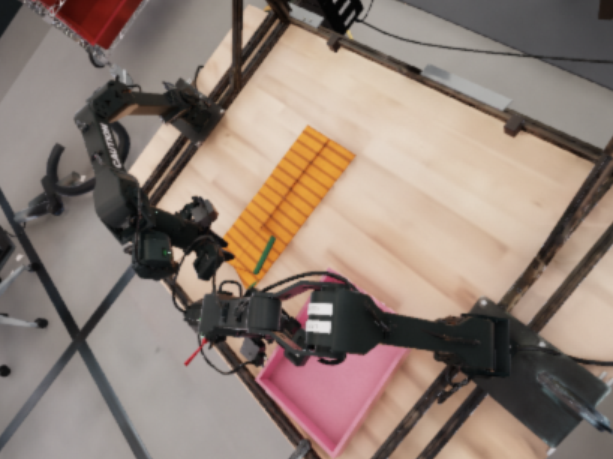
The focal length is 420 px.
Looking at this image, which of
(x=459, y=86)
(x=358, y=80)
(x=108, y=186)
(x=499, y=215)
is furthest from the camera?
(x=358, y=80)

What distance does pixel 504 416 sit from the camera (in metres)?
0.684

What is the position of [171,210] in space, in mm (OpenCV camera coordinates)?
(-378, -52, 1154)

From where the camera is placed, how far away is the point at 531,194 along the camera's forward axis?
2.506 feet

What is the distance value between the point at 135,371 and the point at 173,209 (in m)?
1.294

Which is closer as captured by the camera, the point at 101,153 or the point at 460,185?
the point at 101,153

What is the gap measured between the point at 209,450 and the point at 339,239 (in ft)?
4.497

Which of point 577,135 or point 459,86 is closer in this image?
point 459,86

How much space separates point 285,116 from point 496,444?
0.832 metres

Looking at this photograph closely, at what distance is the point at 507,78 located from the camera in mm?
1669

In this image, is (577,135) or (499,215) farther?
(577,135)

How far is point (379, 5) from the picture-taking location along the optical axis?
6.682 feet

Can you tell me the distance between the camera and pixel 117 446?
199.1 centimetres

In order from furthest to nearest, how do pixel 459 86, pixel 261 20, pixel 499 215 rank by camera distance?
pixel 261 20
pixel 459 86
pixel 499 215

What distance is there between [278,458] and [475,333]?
4.423 ft

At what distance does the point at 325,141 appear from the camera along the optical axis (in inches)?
38.61

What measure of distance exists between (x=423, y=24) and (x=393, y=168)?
4.327ft

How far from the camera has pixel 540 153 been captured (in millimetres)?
777

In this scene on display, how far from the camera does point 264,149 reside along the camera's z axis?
106.9 centimetres

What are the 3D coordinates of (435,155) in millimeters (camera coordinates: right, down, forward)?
(262, -152, 864)

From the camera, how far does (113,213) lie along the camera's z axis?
67.5 cm

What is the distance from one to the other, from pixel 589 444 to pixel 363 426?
921mm

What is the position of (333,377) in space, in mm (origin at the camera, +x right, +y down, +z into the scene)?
(51, 292, 820)
